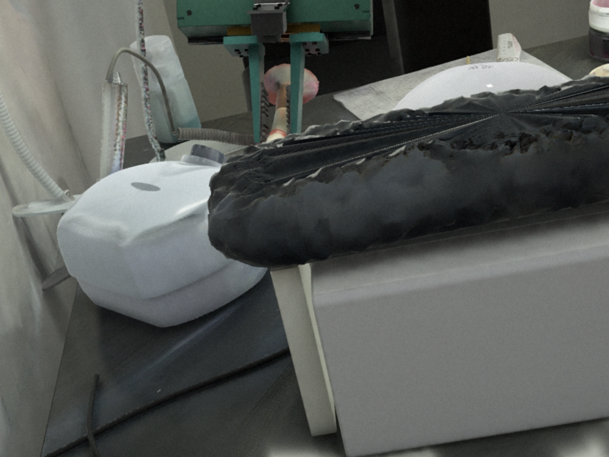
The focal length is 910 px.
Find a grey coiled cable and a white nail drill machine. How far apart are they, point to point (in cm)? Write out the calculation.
Grey coiled cable: at (237, 140), depth ≈ 82.7 cm
White nail drill machine: at (130, 272), depth ≈ 58.1 cm
Offset in the image plane ≈ 12.5 cm
Depth offset = 82.7 - 58.1 = 24.6 cm
Distance = sqrt(offset in the image plane^2 + depth offset^2) = sqrt(12.5^2 + 24.6^2) = 27.6 cm
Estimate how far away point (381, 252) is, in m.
0.448
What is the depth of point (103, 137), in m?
0.688
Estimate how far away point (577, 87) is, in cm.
47.0
